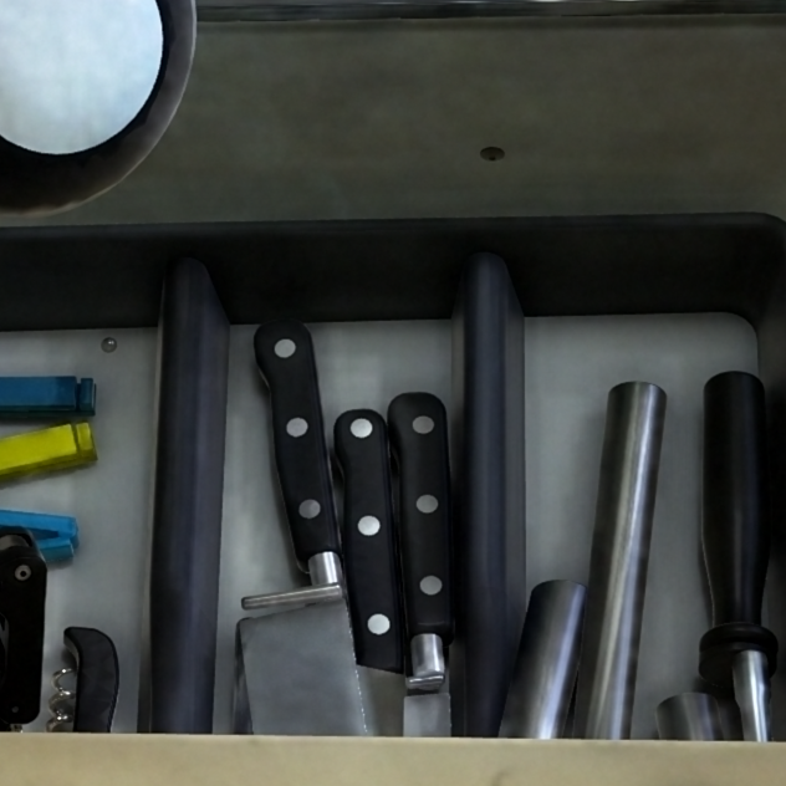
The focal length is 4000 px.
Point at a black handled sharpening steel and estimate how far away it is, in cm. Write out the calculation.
Pixel: (743, 571)
Edges: (703, 555), (769, 556)
Size in pixels = √((769 - 703)² + (556 - 555)²) = 66 px
True size ≈ 2.2 cm
Distance from the camera = focal length · true size / size in pixels = 4000 · 2.2 / 66 = 133.3 cm
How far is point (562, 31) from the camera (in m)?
1.353
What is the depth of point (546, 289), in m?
1.445
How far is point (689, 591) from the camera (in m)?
1.396
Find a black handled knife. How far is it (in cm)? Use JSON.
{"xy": [367, 577], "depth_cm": 139.9}
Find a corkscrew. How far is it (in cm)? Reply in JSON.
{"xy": [103, 668], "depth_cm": 139.8}
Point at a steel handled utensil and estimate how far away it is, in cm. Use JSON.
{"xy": [612, 665], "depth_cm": 135.3}
